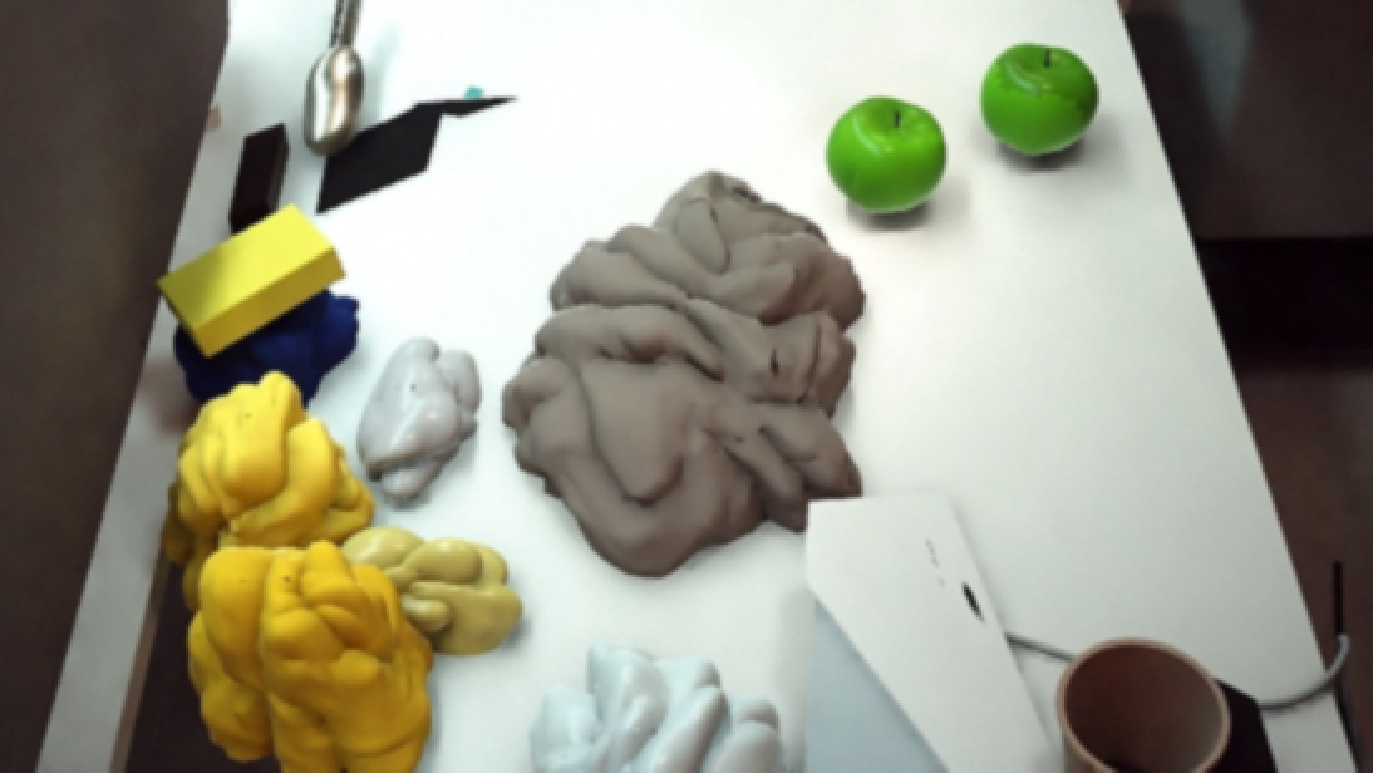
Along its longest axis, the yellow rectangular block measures 10 centimeters.
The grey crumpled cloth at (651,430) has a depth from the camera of 102 centimeters.
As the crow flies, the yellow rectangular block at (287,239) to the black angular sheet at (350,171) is 19 centimeters.
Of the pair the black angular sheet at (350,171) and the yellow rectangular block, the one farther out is the black angular sheet.
